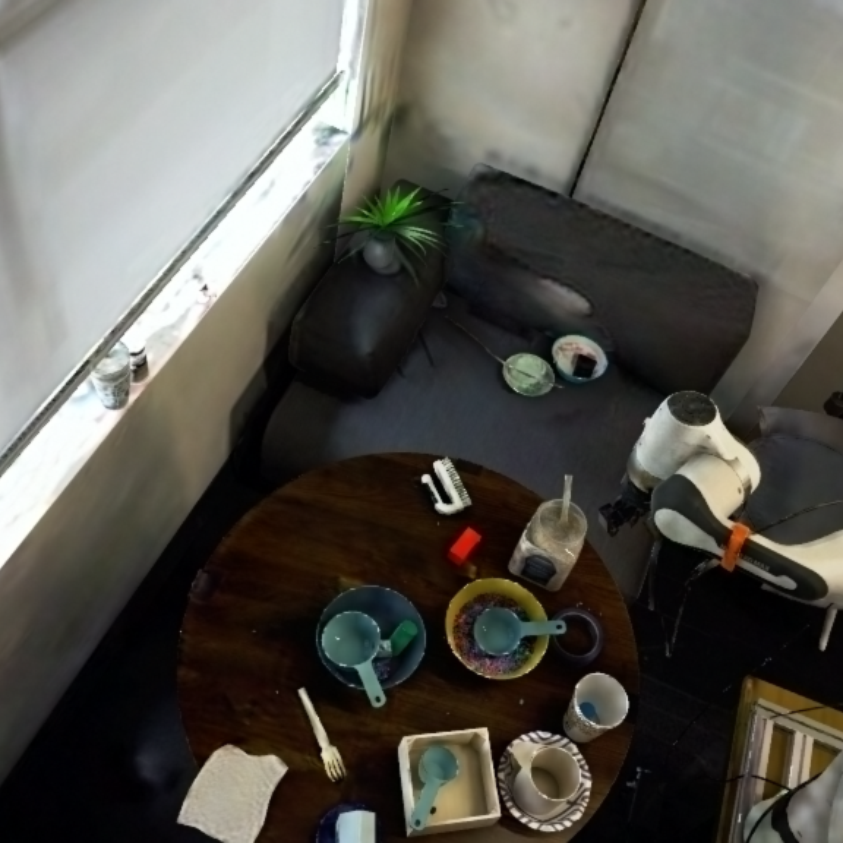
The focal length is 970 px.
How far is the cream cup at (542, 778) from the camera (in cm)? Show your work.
Real size ≈ 10.4 cm
Edges: (515, 778), (581, 778)
Size in pixels = 581 - 515 = 66 px
Distance = focal length × real size / size in pixels = 970 × 10.4 / 66 = 152.8 cm
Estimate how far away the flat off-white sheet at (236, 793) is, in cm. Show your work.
Real size ≈ 11.3 cm
Edges: (197, 776), (267, 807)
Size in pixels = √((267 - 197)² + (807 - 776)²) = 77 px
Distance = focal length × real size / size in pixels = 970 × 11.3 / 77 = 142.4 cm
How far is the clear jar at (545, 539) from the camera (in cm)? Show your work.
Real size ≈ 9.9 cm
Edges: (525, 529), (577, 556)
Size in pixels = √((577 - 525)² + (556 - 529)²) = 59 px
Distance = focal length × real size / size in pixels = 970 × 9.9 / 59 = 162.8 cm
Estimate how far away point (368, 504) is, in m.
1.741
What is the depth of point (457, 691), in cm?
158.2
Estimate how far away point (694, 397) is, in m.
1.365
